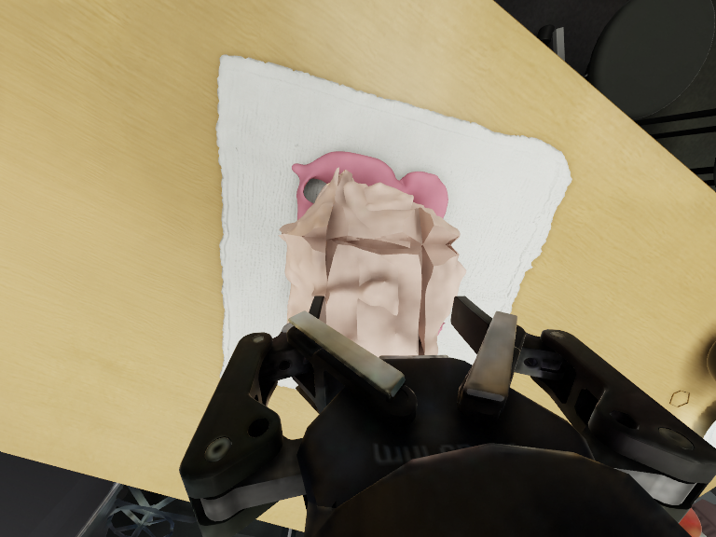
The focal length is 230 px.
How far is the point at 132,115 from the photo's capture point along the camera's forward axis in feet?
0.829

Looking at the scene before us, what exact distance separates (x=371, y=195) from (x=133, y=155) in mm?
281

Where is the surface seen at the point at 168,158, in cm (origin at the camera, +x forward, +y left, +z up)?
(26.7, 21.9, 12.6)

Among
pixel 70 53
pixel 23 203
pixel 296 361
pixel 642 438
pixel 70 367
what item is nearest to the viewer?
pixel 642 438

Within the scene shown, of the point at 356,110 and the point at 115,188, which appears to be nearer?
the point at 356,110

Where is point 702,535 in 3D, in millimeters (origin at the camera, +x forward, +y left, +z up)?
(532, -792, -614)

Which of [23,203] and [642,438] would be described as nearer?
[642,438]

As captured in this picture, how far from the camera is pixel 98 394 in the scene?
14.72 inches

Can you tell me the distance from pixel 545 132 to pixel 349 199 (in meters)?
0.258

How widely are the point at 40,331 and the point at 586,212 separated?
77.4 centimetres

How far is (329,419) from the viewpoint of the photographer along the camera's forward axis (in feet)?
0.232

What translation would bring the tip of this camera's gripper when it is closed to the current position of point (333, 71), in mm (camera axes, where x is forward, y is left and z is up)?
(73, 48, 232)

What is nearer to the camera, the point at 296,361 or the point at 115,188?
the point at 296,361

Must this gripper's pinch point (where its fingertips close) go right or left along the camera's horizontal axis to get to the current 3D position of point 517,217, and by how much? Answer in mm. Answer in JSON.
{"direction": "right", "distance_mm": 183}

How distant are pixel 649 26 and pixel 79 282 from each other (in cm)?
145.8

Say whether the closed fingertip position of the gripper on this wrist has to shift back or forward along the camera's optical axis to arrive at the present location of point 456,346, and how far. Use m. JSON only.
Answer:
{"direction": "forward", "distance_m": 0.186}

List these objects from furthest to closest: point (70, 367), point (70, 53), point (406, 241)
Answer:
point (70, 367) > point (70, 53) > point (406, 241)

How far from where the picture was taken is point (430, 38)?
0.784 feet

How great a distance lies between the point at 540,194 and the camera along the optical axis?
28.8 centimetres

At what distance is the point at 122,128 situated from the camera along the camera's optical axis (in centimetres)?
25.6

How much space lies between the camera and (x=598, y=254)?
0.322m

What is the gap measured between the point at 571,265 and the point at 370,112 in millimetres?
339

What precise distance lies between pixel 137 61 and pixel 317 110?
0.187 m

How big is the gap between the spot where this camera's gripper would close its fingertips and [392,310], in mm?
10

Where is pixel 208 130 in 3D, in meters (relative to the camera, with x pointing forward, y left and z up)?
(0.260, 0.168, 0.154)

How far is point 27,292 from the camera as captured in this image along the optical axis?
12.37 inches

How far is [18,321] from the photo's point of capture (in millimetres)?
328
